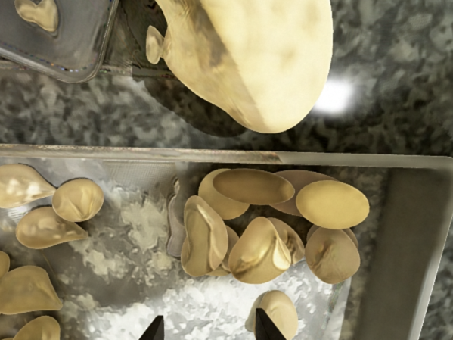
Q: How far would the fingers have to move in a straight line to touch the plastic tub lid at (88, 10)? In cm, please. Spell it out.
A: twenty-one centimetres
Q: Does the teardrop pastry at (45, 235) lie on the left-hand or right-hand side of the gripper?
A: left
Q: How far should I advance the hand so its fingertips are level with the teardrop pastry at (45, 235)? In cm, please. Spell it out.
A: five centimetres
